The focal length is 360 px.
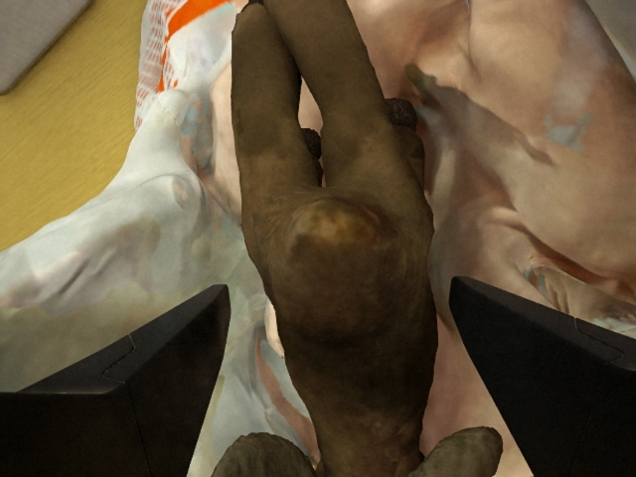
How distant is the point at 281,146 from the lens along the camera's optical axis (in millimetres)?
100

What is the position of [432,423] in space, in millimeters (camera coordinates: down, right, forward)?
(71, 44, 139)

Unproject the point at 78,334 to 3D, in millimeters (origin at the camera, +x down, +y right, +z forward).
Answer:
(34, -84, 128)

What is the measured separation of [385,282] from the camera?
73 millimetres

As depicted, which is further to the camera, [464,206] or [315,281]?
[464,206]

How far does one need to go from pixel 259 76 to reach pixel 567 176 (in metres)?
0.109

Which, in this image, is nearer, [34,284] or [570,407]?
[570,407]

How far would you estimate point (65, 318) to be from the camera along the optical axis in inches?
4.91

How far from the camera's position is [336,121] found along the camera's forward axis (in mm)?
101

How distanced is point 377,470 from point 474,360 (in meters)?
0.055

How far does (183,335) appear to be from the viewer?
75 mm

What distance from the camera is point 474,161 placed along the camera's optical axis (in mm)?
151

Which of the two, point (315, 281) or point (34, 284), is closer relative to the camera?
point (315, 281)

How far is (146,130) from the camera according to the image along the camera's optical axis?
165mm

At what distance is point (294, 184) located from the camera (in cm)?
9.6

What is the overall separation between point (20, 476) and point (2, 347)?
0.297 ft

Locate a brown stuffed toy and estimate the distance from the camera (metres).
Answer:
[357,238], 0.067 metres

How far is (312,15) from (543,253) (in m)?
0.122
